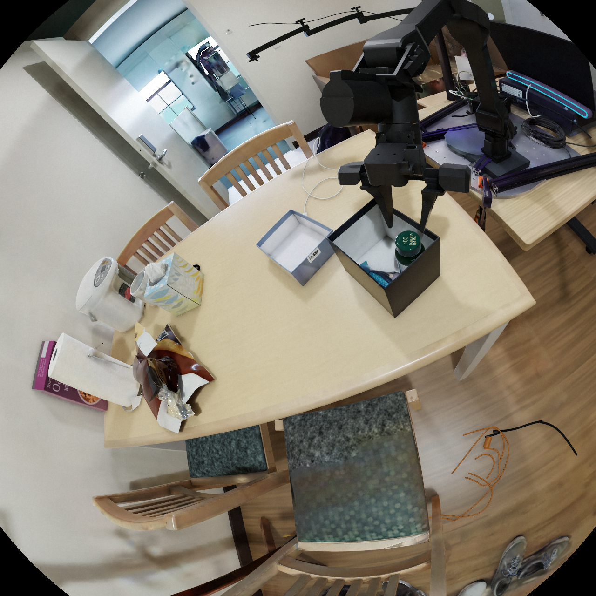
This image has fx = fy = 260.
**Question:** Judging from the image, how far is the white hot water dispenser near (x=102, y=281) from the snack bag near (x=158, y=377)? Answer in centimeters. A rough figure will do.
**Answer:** 45 cm

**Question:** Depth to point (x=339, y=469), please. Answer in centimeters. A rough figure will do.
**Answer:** 59 cm

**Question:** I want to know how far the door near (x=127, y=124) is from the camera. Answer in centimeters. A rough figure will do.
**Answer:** 125 cm

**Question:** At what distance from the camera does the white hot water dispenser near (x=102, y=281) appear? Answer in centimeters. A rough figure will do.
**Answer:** 68 cm

